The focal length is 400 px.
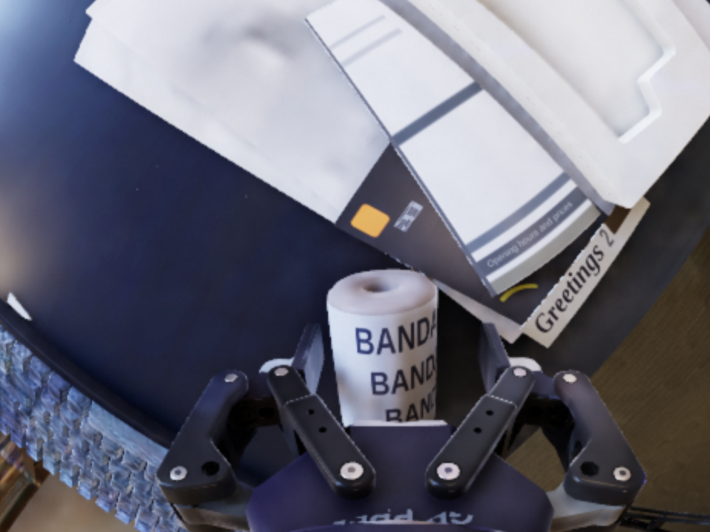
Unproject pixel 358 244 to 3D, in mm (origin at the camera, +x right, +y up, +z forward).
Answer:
(1, 10, 184)

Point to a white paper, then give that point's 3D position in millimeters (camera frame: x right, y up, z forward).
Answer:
[198, 2], at (-75, 118, 145)

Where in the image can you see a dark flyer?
(407, 227)

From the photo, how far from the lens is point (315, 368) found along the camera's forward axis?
0.17 m

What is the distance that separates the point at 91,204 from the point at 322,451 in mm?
185

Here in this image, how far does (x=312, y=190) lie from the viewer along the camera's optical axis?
0.17 m

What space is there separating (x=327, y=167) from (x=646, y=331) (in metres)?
1.23

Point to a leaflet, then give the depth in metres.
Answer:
(410, 80), 0.147 metres

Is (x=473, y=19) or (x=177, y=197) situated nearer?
(x=473, y=19)

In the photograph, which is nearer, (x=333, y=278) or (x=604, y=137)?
(x=604, y=137)

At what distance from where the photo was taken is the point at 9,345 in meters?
0.21

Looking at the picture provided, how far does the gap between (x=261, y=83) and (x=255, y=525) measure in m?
0.16

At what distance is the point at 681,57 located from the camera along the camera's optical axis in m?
0.11

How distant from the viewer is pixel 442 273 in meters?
0.18

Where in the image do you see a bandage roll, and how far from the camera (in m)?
(388, 322), 0.147 m

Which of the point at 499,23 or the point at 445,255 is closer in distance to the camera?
the point at 499,23

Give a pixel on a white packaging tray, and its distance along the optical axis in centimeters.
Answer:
[617,60], 12.5 centimeters

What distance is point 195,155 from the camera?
0.574ft

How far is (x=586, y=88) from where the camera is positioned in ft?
0.43

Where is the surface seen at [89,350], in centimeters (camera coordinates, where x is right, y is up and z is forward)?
(-18.2, -5.8, 22.7)

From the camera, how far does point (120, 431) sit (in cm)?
22.1

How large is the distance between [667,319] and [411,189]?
1.24 metres
